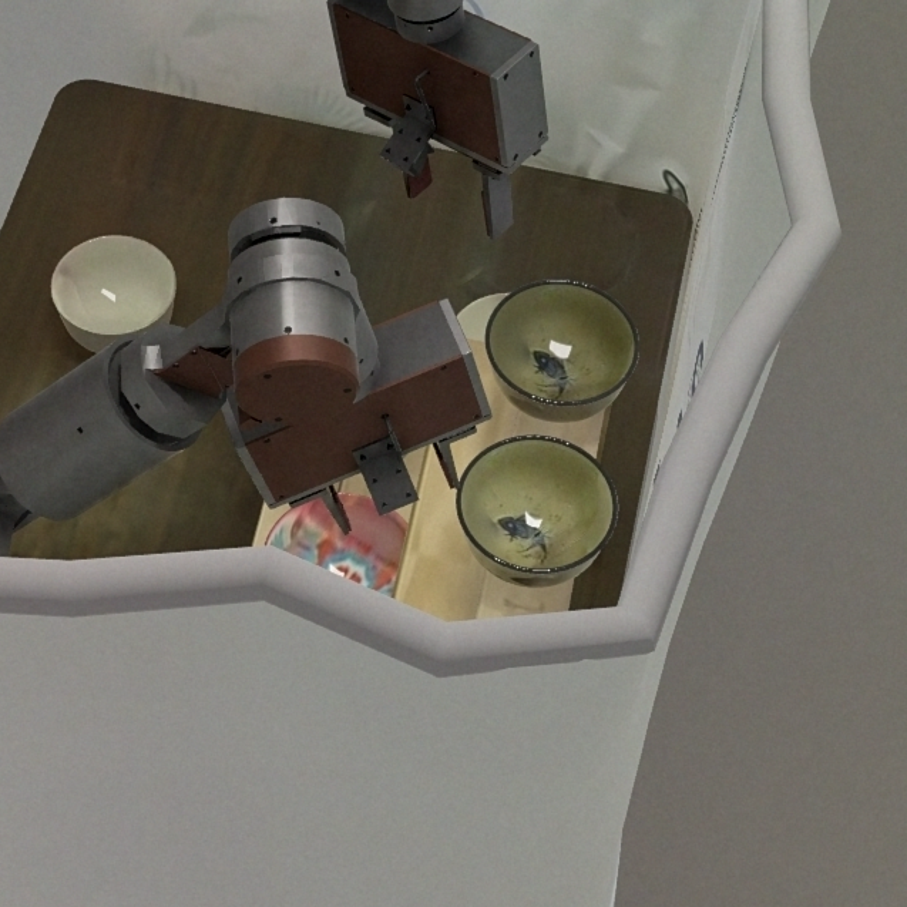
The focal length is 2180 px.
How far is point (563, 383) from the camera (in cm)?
164.2
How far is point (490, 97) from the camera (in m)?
1.426
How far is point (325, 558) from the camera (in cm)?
168.7
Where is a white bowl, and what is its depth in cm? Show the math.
Location: (96, 274)
Edges: (58, 310), (170, 264)
Size in the image = √((170 - 58)² + (310 - 264)²) = 121 px
Real size ≈ 10.5 cm
Distance from the camera = focal length · real size / size in the image = 2180 · 10.5 / 121 = 189.2 cm
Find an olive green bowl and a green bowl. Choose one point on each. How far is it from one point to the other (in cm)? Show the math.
Olive green bowl: pixel (565, 369), depth ≈ 164.8 cm
Green bowl: pixel (509, 500), depth ≈ 157.7 cm
Gap across the image ≈ 11.0 cm
Depth gap = 164.8 - 157.7 = 7.1 cm
Distance = √(gap across the image² + depth gap²) = √(11.0² + 7.1²) = 13.1 cm
